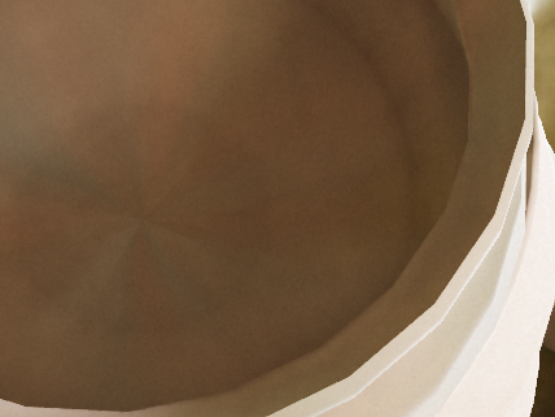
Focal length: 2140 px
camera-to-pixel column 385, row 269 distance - 441 millimetres
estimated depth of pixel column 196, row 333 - 446 millimetres
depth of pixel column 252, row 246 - 456 millimetres
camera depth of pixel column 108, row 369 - 440 millimetres
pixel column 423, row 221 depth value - 441 millimetres
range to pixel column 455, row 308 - 397 millimetres
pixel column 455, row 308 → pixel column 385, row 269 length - 45 millimetres
